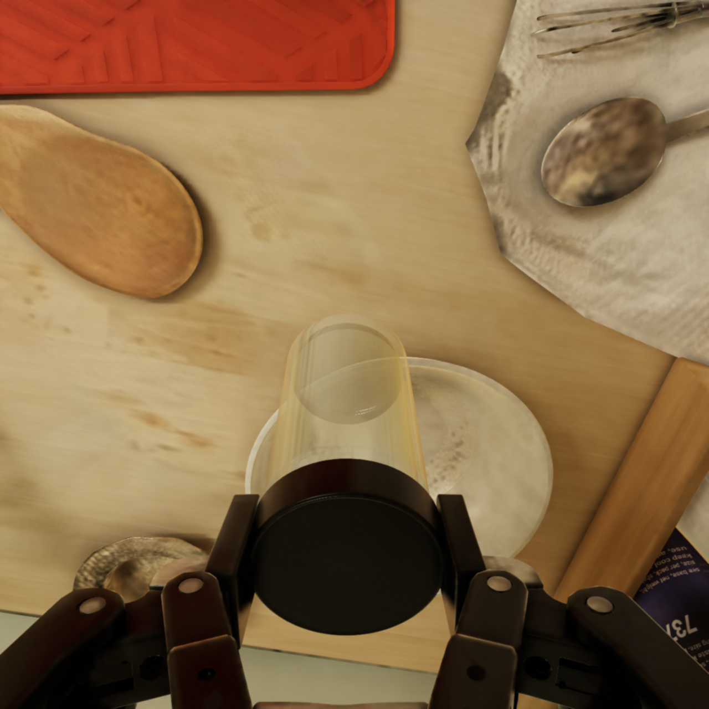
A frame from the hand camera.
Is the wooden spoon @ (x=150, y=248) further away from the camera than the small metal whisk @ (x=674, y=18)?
yep
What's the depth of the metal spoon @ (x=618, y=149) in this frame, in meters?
0.274
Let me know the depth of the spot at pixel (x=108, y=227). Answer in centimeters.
29.0
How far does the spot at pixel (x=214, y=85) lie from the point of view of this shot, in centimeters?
26.2
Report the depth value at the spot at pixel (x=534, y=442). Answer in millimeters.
293
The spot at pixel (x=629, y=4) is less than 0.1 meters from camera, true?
nope
